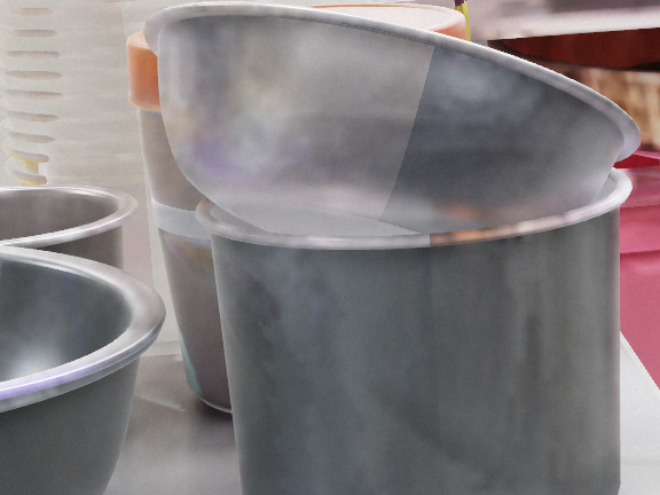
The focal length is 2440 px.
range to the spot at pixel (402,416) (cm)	80.4
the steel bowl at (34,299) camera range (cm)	92.4
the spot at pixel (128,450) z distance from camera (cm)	98.0
